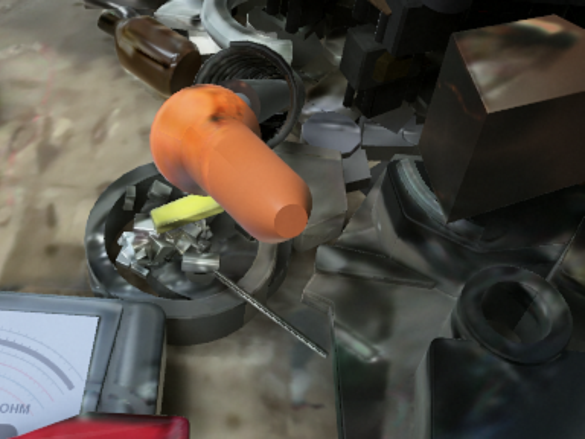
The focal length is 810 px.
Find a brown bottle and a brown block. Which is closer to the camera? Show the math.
Brown bottle: at (157, 63), depth ≈ 40.0 cm
Brown block: at (468, 150), depth ≈ 28.2 cm
Depths: 28.2 < 40.0
Closer to the camera: brown block
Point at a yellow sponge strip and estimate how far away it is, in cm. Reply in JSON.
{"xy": [165, 221], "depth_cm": 33.0}
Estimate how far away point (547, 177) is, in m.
0.309
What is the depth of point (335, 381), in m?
0.313
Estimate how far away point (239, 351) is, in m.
0.327
